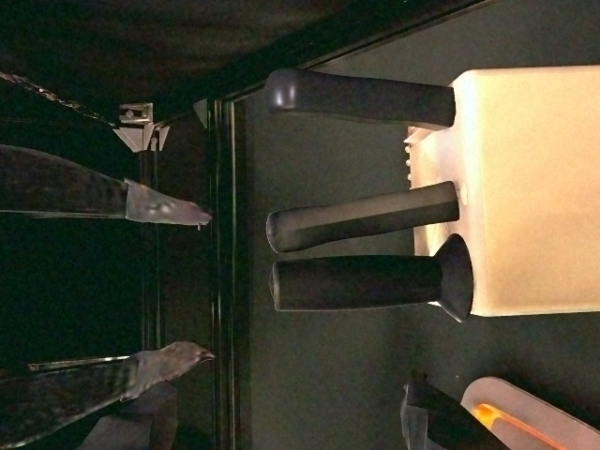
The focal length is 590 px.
is the spot at <325, 59> behind the black handled knife at <325, 93> depth-wise
yep
What's nearer the camera in this picture, the spot at <40, 365> or the toy sharpening steel at <332, 282>? Reply in plain English.
The toy sharpening steel at <332, 282> is nearer.
what depth is the spot at <493, 155> at
Measure in mm. Reply in plain English.
The spot at <493, 155> sits about 162 mm away.
Along the viewing direction, how far away is the spot at <36, 58>, in mm? Reply in plain English.
About 476 mm.
